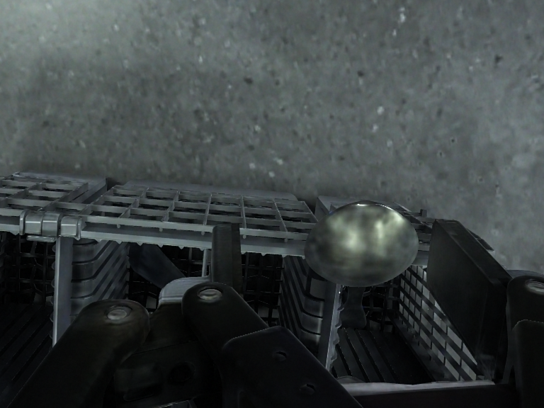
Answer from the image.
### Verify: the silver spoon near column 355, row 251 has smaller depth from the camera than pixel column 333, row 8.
Yes

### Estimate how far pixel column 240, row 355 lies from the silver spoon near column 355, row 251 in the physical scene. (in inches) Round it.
They're about 3 in apart.

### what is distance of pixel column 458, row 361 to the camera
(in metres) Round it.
0.34 m, roughly.

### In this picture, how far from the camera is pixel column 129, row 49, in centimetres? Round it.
Somewhere near 29 cm.

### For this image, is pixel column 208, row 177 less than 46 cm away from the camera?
Yes

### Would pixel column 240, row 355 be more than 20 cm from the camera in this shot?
No

